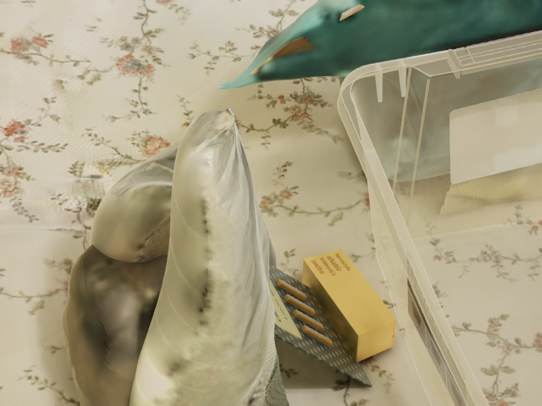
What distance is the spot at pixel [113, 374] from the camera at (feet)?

roughly 6.2 ft

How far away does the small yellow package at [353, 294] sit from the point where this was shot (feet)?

roughly 6.8 ft

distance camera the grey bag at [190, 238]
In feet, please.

roughly 5.9 ft

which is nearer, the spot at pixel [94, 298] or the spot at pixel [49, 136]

the spot at pixel [94, 298]

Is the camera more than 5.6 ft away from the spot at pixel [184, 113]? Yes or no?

yes

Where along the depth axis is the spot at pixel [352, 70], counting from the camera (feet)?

roughly 6.7 ft

